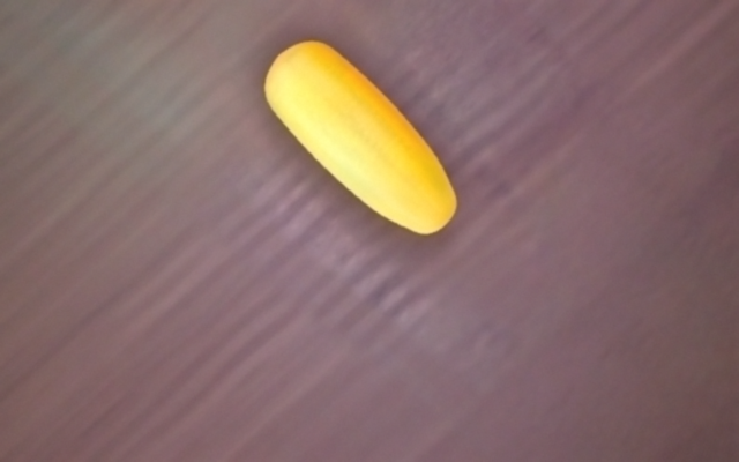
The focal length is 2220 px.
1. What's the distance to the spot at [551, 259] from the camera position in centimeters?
Approximately 46.0cm
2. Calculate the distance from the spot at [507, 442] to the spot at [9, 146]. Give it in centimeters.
Approximately 12.0cm
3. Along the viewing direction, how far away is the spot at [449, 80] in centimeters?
Approximately 46.4cm
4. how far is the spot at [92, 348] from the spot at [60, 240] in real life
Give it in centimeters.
Approximately 2.3cm
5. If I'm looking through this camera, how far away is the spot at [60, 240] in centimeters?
Approximately 46.0cm
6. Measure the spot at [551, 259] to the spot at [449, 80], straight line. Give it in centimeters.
Approximately 4.3cm
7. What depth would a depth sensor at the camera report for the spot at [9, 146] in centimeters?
Approximately 46.2cm
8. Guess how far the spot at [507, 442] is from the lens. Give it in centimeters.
Approximately 45.5cm
